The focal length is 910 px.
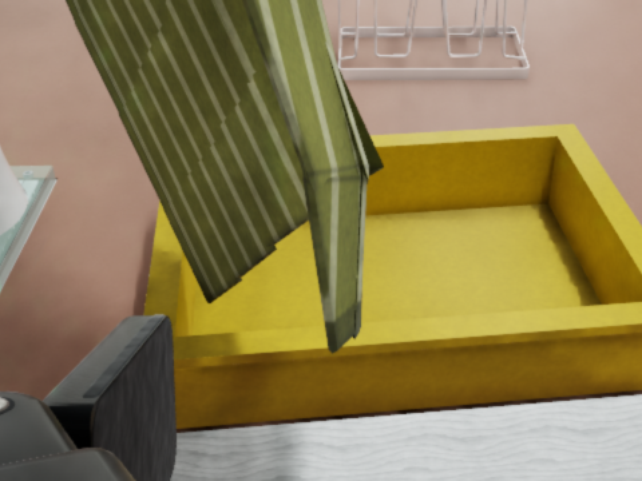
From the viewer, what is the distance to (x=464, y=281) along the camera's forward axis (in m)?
0.747

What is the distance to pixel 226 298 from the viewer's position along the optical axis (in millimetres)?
739

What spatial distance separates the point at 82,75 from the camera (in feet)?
3.681

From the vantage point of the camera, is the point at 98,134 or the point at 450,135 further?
the point at 98,134

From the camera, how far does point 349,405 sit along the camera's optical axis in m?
0.627

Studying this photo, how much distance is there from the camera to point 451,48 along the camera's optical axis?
1163 mm

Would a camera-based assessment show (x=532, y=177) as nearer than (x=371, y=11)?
Yes

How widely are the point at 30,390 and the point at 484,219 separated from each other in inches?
16.21

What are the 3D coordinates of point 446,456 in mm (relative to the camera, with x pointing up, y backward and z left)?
(-110, -462, -64)

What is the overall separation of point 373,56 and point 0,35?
1.656 feet

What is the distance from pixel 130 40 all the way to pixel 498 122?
0.507 metres

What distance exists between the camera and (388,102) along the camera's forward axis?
1039 millimetres

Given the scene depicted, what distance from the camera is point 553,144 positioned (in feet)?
2.645

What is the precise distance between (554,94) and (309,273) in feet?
1.454

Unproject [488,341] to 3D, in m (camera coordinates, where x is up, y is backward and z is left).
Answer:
(-0.065, -0.585, -0.109)

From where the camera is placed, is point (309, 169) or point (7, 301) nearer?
point (309, 169)

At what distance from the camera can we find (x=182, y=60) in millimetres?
542
